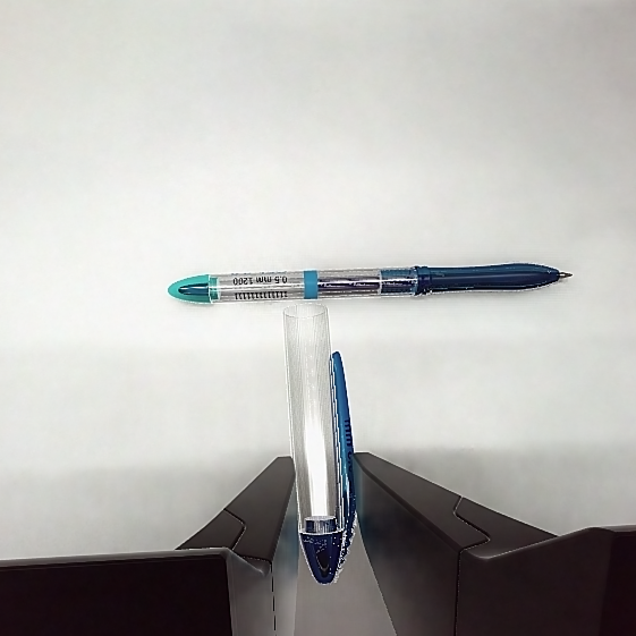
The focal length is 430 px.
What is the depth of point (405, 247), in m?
0.16
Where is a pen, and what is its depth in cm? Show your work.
Position in the image: (393, 278)
Edges: (167, 291), (570, 274)
Apparent size = √((570 − 167)² + (291 − 274)²) = 403 px
True size ≈ 13.7 cm
Distance from the camera = focal length × true size ÷ apparent size = 430 × 13.7 ÷ 403 = 14.6 cm
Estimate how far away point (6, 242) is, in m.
0.16
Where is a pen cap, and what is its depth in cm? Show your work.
Position in the image: (324, 484)
Edges: (311, 302), (331, 582)
Apparent size = √((331 − 311)² + (582 − 302)²) = 281 px
True size ≈ 6.4 cm
Distance from the camera = focal length × true size ÷ apparent size = 430 × 6.4 ÷ 281 = 9.8 cm
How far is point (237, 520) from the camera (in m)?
0.07
